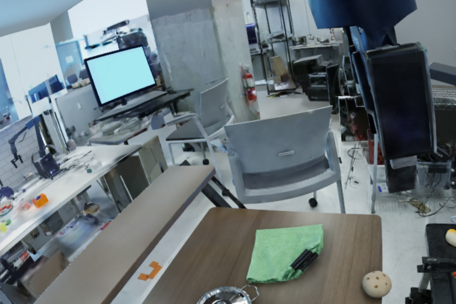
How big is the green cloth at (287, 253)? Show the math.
Real size ~ 14.0 cm
Edges: (251, 257), (320, 251)
Size in the image = sqrt((320 - 251)**2 + (257 - 251)**2) = 69 px
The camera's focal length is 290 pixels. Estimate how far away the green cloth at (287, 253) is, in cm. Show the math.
Distance from the camera = focal length * real size / size in the image = 290 * 14.0 / 69 = 58.8 cm
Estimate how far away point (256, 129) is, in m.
1.16
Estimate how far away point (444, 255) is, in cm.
48.6
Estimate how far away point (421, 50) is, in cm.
11.6
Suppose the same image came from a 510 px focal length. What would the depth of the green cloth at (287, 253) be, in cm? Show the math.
Distance from the camera = focal length * real size / size in the image = 510 * 14.0 / 69 = 103.5 cm
